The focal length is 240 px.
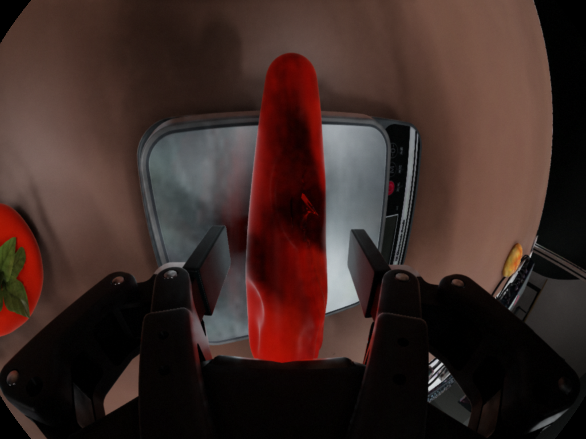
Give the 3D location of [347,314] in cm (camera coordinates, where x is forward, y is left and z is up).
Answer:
(23.7, -5.9, -10.4)

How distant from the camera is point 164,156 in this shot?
0.10 meters

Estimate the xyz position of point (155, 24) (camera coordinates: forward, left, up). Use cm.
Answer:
(9.4, 8.7, 12.3)

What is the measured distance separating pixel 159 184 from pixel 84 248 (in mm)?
100

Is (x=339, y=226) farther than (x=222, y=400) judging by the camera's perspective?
Yes

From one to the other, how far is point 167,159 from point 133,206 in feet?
0.20

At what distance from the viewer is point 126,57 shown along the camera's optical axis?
9.6 cm

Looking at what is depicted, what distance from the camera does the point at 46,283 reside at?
114 millimetres

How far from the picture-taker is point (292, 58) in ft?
0.27

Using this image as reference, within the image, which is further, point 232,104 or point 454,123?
point 454,123

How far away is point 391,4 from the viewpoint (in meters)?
0.14

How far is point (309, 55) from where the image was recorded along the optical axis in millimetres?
136

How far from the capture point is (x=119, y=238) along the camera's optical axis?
13.3 cm

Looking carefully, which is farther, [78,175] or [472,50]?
[472,50]

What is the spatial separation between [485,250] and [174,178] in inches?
19.30

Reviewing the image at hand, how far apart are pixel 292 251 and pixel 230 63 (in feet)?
0.40

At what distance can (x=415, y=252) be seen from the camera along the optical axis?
0.801 feet
